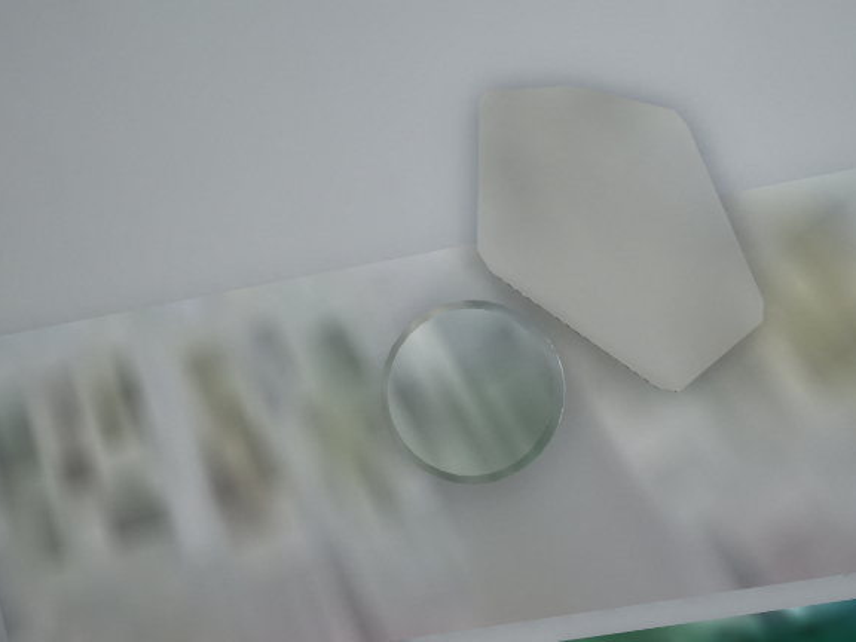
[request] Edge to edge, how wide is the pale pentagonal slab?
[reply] 3.0 inches
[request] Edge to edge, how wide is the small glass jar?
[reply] 2.1 inches
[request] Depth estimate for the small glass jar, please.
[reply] 12.7 inches
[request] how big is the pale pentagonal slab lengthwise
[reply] 4.4 inches
